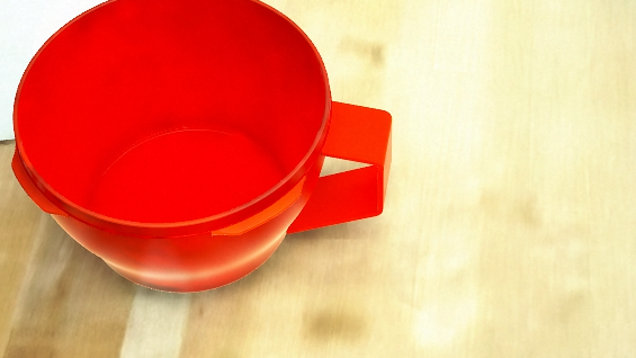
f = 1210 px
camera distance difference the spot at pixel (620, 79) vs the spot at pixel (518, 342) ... 94 millimetres
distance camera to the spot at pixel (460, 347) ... 540 millimetres
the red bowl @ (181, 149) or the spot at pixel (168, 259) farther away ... the red bowl @ (181, 149)
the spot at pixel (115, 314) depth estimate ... 553 millimetres
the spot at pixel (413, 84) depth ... 634 millimetres
